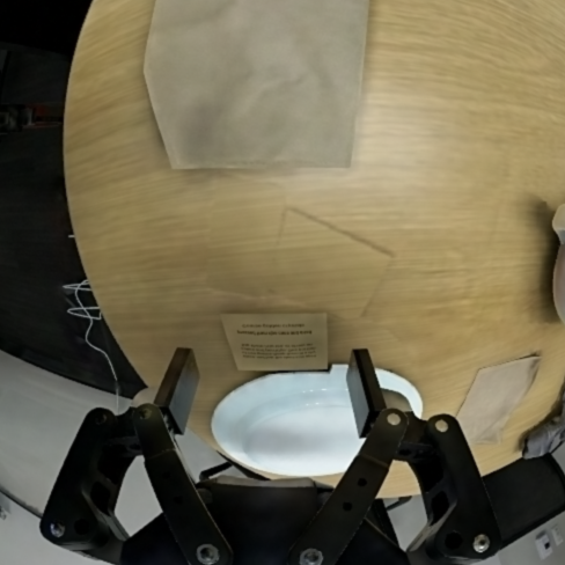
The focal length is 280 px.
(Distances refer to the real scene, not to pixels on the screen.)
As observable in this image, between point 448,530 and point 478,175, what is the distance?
161mm

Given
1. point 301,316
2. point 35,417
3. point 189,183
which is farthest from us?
point 35,417

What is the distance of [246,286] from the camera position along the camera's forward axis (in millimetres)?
153

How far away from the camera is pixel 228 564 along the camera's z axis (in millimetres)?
42

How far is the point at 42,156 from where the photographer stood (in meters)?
0.720

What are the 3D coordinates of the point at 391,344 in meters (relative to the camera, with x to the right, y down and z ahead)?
(0.073, 0.041, 0.172)

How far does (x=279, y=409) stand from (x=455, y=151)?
0.196 m

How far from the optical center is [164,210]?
0.133 metres

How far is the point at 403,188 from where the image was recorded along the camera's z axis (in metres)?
0.126

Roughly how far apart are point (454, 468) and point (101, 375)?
1.631 m

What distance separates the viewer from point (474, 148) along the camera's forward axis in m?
0.113

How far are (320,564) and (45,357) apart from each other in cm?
188.2

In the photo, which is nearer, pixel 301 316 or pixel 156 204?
pixel 156 204

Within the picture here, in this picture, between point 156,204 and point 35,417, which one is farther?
point 35,417

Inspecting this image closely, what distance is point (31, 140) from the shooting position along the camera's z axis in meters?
0.682

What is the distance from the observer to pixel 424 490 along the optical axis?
7.6 centimetres

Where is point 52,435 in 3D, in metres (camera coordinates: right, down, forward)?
(-1.064, 0.710, 0.836)
